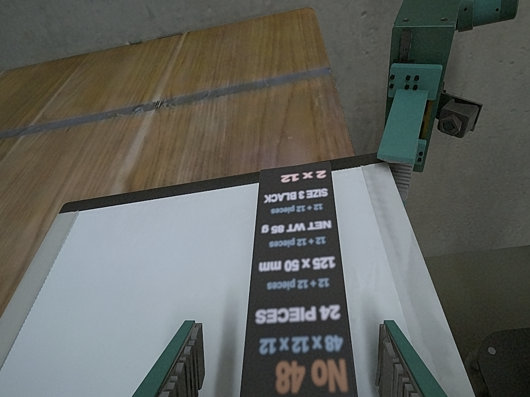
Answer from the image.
In gripper coordinates, how is the black box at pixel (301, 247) offset from the fingertips? (Unit: centimeters) Return JSON. Count right and up and forward as positive.

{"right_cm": 0.6, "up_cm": 3.0, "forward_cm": 3.8}

Need to know: does aligning with point (307, 54) require a leftward move of the jaws? Return JSON.

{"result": false}

Where do I need to move, side to side and up and down, to be pointing at point (18, 199)? (Unit: centimeters) Return JSON. Count right and up as positive.

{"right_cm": -26.8, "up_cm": 2.8}

